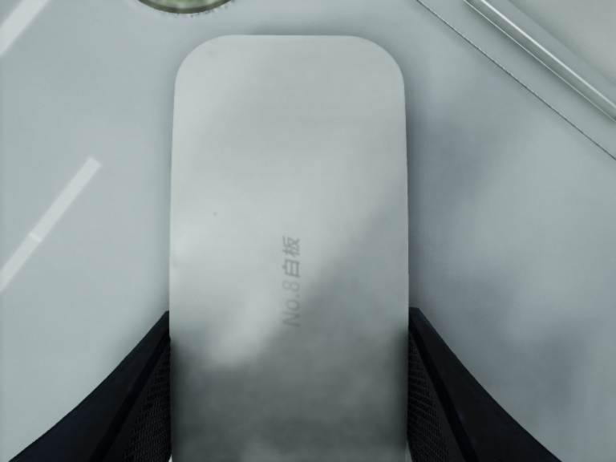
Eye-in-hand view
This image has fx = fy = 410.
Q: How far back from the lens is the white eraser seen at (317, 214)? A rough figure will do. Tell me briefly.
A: Maybe 10 centimeters.
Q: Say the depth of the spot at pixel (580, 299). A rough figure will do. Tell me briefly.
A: About 13 centimeters from the camera.
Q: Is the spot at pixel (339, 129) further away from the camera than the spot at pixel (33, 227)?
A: No.
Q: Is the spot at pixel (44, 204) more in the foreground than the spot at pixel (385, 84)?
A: No.
